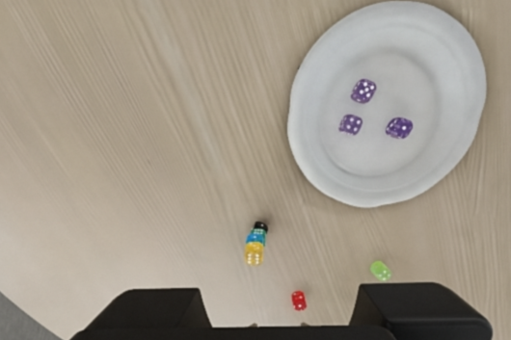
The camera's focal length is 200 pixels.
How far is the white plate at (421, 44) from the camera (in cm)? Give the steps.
True size ≈ 15.3 cm
Opposite edges: (290, 104), (483, 104)
Size in the image = 483 − 290 = 193 px
Distance from the camera = focal length × true size ÷ size in the image = 200 × 15.3 ÷ 193 = 15.9 cm
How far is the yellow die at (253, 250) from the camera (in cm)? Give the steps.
True size ≈ 1.8 cm
Opposite edges: (253, 241), (253, 265)
Size in the image = 265 − 241 = 24 px
Distance from the camera = focal length × true size ÷ size in the image = 200 × 1.8 ÷ 24 = 15.0 cm
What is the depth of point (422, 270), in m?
0.21
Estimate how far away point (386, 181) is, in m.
0.18
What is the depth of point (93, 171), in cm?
19.2
